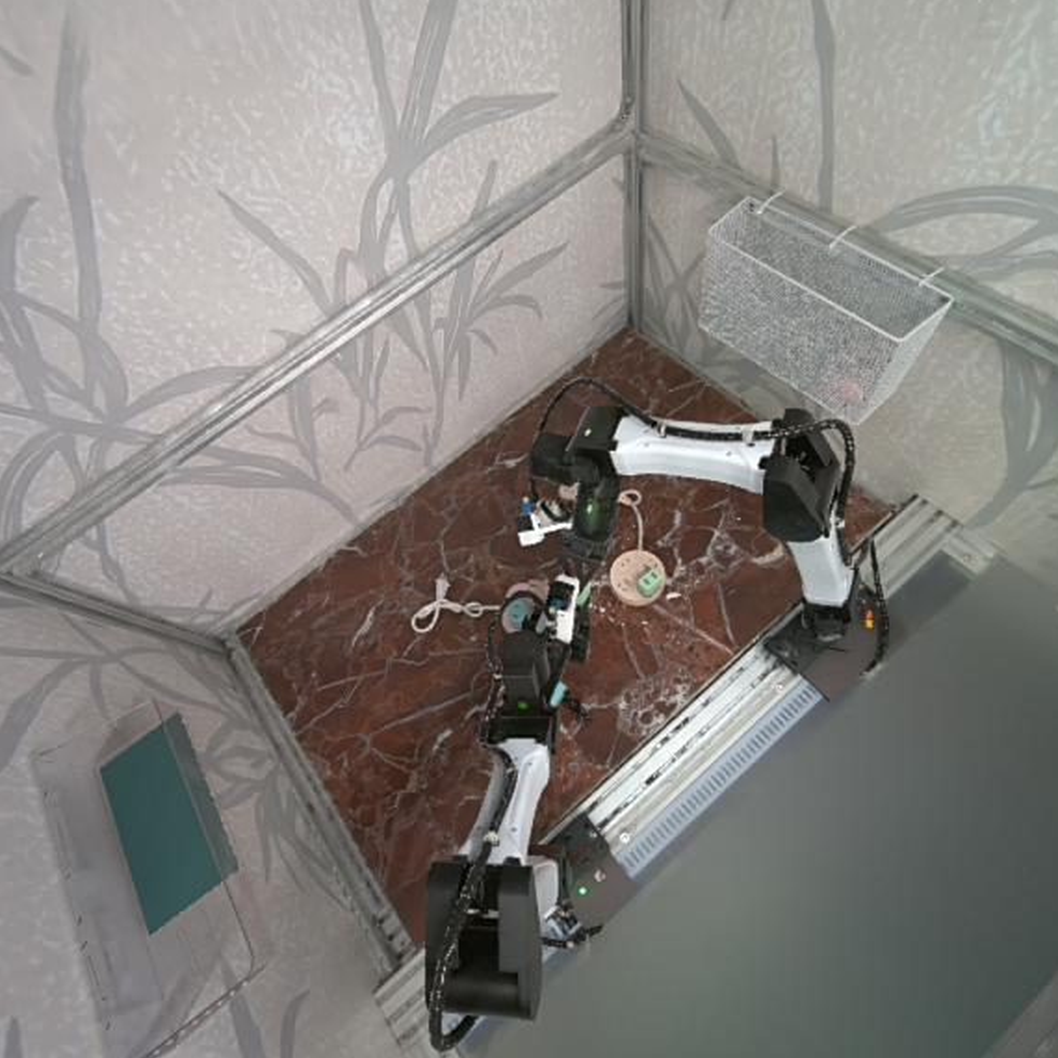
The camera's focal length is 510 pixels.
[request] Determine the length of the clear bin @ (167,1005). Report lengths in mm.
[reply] 340 mm
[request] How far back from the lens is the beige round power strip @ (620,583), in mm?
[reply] 942 mm
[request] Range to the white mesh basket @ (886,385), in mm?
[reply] 741 mm
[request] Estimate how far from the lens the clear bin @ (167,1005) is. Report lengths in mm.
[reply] 513 mm
